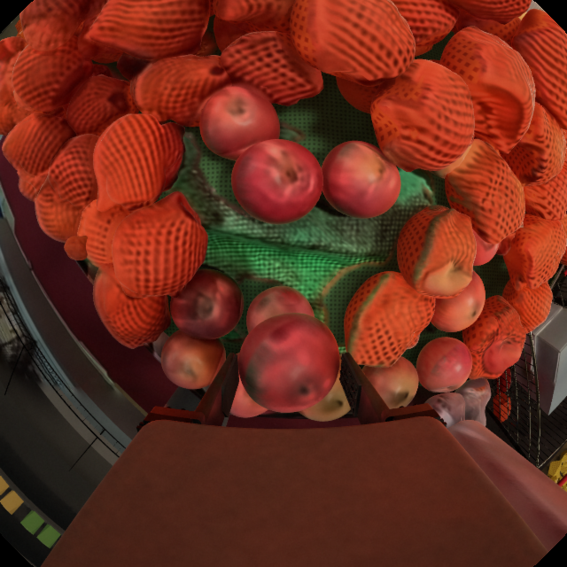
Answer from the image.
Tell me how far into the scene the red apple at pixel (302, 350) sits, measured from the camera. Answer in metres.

0.172 metres.

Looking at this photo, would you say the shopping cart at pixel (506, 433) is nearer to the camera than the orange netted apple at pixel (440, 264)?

No.

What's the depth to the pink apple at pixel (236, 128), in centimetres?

19.6 centimetres.

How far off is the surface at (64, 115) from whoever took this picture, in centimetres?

21.7 centimetres.

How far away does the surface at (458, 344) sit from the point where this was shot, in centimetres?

26.5 centimetres.

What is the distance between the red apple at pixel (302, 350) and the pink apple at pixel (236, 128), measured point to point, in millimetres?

188 millimetres.

